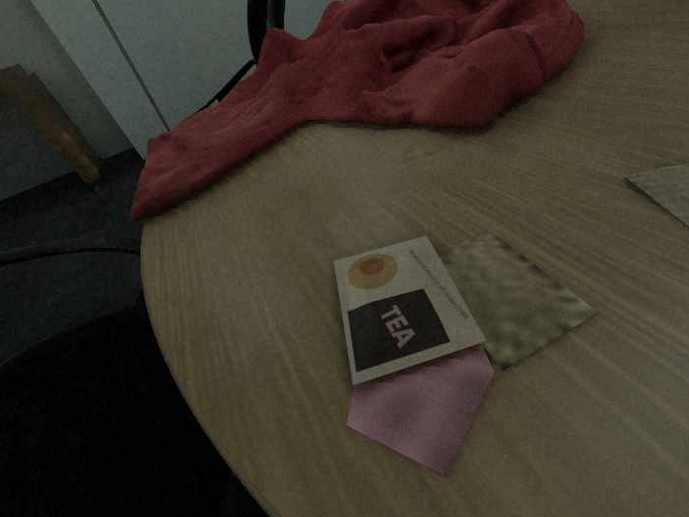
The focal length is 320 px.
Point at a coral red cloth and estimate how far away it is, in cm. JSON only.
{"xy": [427, 74], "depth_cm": 28.8}
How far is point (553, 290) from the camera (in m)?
0.131
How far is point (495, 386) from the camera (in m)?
0.110
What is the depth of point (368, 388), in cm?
11.8
